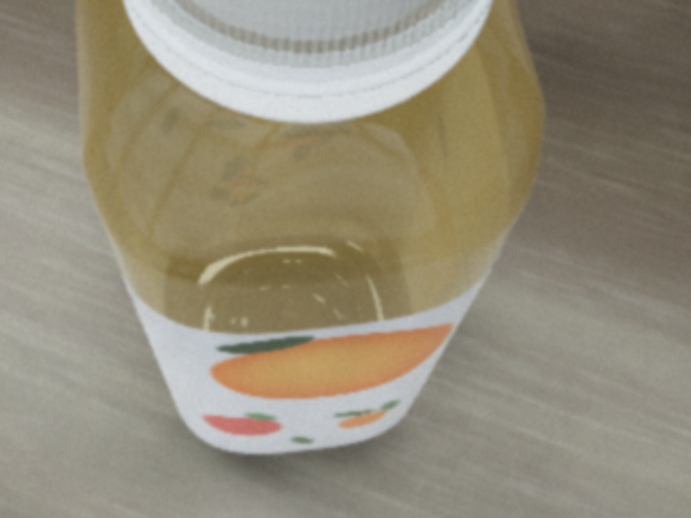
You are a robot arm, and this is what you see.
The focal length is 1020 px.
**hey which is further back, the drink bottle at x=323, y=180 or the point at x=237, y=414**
the point at x=237, y=414

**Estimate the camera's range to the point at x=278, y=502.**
about 0.245 metres

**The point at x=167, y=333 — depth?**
about 0.151 metres

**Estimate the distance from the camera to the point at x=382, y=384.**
about 0.185 metres

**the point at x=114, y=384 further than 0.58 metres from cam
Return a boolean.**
false

